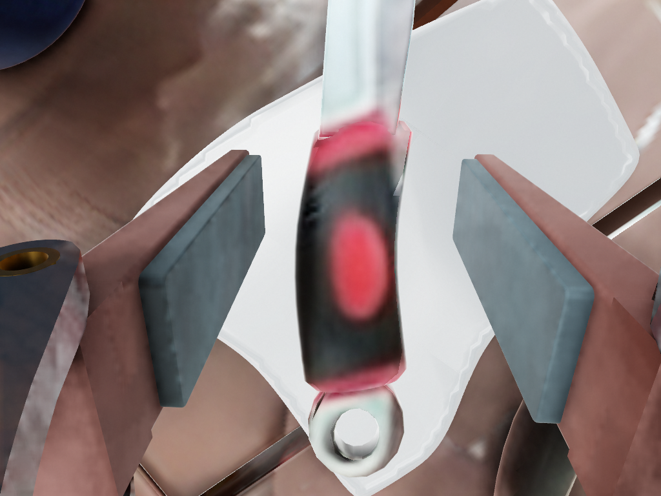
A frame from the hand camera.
Find the distance between pixel (192, 50) and the camera. Answer in centimetres.
=> roughly 11.7cm
Compare pixel (221, 404) with pixel (323, 100): which one is closer to the camera?
=> pixel (323, 100)
When you look at this photo, can you tell me which of the two, pixel (328, 16) or pixel (142, 223), is positioned farther away from the camera that took it?
=> pixel (328, 16)
Give the depth of pixel (246, 378) relative to the camera. Answer in centimetres.
=> roughly 12.6cm
